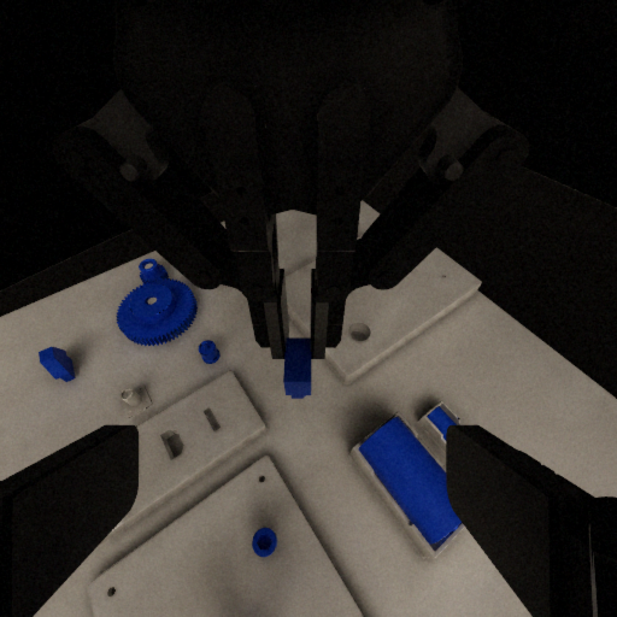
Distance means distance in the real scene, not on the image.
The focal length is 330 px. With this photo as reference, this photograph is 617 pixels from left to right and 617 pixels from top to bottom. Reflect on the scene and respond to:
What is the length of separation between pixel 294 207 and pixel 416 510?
0.168 meters

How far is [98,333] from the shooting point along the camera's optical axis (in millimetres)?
268

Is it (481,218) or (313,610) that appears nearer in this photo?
(313,610)

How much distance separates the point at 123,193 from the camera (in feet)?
0.311

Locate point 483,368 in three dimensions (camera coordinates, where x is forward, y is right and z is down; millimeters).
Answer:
(249, 134, 46)

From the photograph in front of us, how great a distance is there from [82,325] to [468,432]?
29.8 centimetres

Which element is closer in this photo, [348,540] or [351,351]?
[348,540]

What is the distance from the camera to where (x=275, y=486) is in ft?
0.646

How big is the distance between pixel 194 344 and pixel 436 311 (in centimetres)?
19.6

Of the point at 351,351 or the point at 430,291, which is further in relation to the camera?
the point at 430,291

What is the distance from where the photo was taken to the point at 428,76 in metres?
0.076

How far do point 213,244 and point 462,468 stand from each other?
104 millimetres

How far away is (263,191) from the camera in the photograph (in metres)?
0.089

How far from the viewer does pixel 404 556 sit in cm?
18.4

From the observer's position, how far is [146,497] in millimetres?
194

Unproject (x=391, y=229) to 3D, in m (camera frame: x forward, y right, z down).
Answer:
(0.124, 0.031, -0.030)

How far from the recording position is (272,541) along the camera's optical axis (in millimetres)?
166

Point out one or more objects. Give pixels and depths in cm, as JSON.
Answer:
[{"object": "large blue cylinder", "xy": [418, 499], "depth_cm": 17.3}, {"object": "narrow blue cylinder", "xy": [442, 422], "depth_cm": 21.2}]
